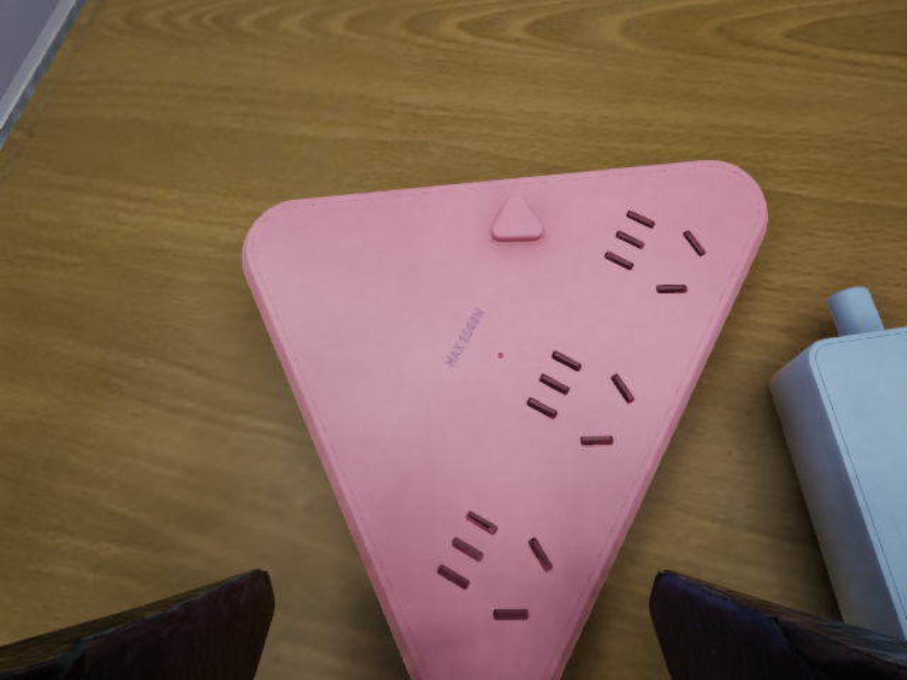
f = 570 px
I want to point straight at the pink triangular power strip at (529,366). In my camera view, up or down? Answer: Up.
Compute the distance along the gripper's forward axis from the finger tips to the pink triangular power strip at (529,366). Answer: 1.2 in.
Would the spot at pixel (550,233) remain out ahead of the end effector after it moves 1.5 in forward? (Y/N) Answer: Y.
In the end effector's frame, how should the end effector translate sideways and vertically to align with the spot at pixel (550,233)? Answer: 0.9 in to the right, 2.1 in up.
